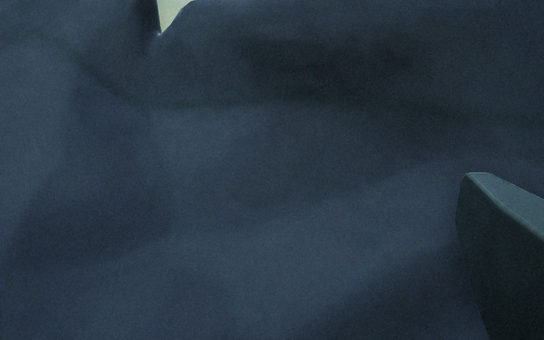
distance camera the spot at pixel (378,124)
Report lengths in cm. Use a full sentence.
The distance from the camera to the spot at pixel (378,124) is 13.4 cm.
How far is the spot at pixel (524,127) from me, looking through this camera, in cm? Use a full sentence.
The spot at pixel (524,127) appears at a camera distance of 13.4 cm.
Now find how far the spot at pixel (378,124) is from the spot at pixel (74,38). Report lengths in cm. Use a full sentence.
Measured point to point, the spot at pixel (74,38) and the spot at pixel (378,124) are 7.8 cm apart.
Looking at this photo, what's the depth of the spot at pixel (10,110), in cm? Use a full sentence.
Relative to the camera, the spot at pixel (10,110) sits at a depth of 13.3 cm.
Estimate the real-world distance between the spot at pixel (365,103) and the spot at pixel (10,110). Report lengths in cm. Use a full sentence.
Between the spot at pixel (365,103) and the spot at pixel (10,110), the distance is 8.2 cm.
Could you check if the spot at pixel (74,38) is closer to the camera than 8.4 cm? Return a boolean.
False
